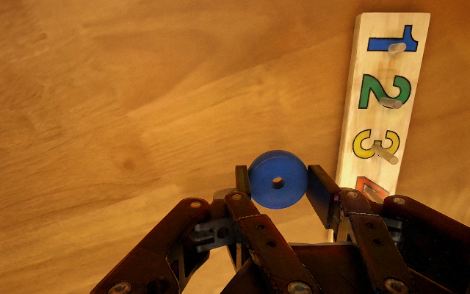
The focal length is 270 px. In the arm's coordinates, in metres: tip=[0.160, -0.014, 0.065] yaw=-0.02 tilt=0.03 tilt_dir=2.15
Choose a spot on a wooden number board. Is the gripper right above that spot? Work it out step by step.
Wooden number board: pixel (363, 134)
Going straight down, the gripper lands at: (262, 143)
Gap right in the image ≈ 0.087 m
Gap up in the image ≈ 0.012 m
Image right, in the arm's axes = (cos(yaw), sin(yaw)) = (cos(-0.02), sin(-0.02)) = (1.000, -0.020)
Image up, in the arm's axes = (-sin(yaw), cos(yaw)) = (0.020, 1.000)
Move = gap right × image right + gap up × image up = 0.087 × (1.000, -0.020) + 0.012 × (0.020, 1.000) = (0.087, 0.010) m
New position = tip + move = (0.160, -0.014) + (0.087, 0.010) = (0.247, -0.004) m
Distance to move = √(0.087² + 0.010²) = 0.088 m
Lined up (within 0.02 m)? 0.088 ≥ 0.02, so no
